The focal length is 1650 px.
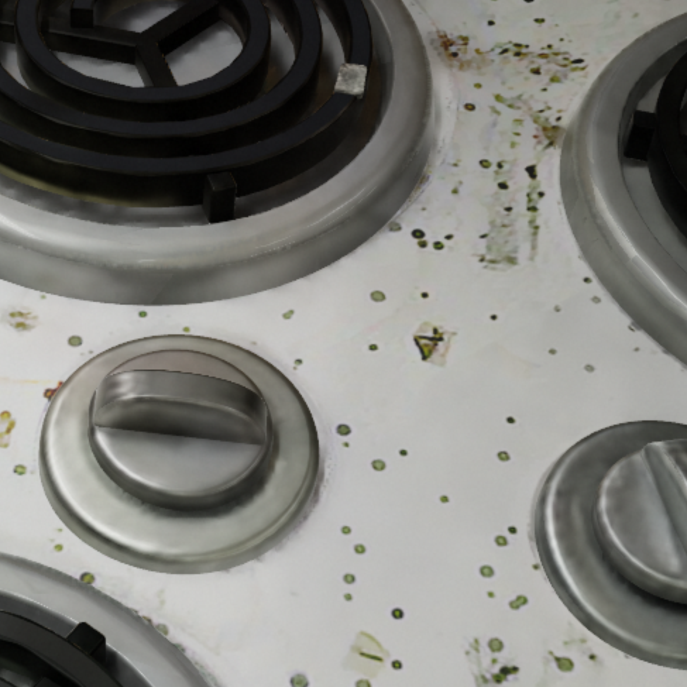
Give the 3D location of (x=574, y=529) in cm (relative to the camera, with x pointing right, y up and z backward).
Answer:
(4.3, -3.5, -30.9)

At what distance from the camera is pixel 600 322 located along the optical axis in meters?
0.35

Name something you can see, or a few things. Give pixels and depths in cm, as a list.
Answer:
- hob knob (188, 447): 30.4 cm

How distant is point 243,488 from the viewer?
0.30m

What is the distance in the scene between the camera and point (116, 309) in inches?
13.35

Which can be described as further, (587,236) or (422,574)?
(587,236)

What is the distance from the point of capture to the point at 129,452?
30.2 cm

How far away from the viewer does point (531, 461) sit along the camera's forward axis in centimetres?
32.5

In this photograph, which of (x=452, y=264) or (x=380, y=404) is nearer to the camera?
(x=380, y=404)

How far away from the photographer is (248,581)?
0.30m

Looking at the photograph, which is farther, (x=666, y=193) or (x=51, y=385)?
(x=666, y=193)

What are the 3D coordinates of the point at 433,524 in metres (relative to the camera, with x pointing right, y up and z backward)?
(0.017, -0.034, -0.313)

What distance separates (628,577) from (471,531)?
3.1cm

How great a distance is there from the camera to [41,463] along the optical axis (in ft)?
1.01

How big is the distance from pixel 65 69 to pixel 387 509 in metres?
0.12

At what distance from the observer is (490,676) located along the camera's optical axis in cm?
29.3

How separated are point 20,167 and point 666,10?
0.580 feet

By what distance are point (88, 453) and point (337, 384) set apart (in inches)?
2.13
